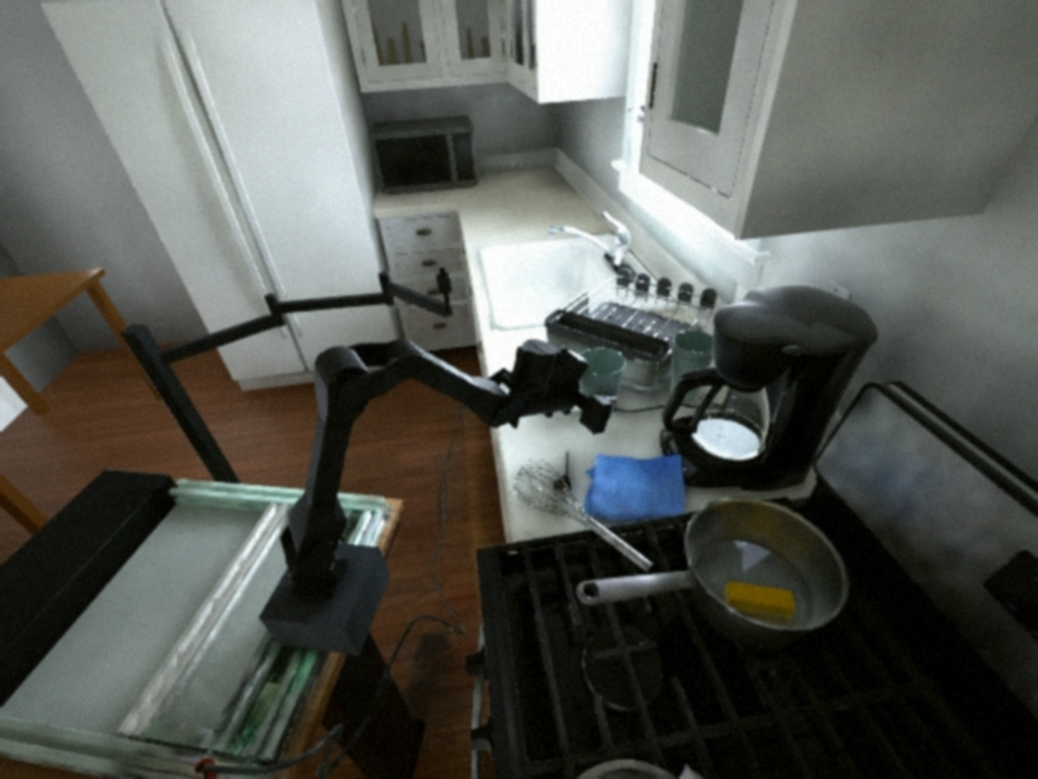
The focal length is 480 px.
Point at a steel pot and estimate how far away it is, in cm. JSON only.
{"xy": [789, 555], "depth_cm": 68.9}
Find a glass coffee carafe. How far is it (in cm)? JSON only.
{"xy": [724, 427], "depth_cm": 84.7}
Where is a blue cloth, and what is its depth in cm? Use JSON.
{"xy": [644, 495], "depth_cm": 87.0}
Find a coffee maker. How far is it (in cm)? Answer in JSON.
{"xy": [777, 335], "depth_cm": 71.1}
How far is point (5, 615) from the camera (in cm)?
82.6
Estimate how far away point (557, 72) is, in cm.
162.5
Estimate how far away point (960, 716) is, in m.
0.582
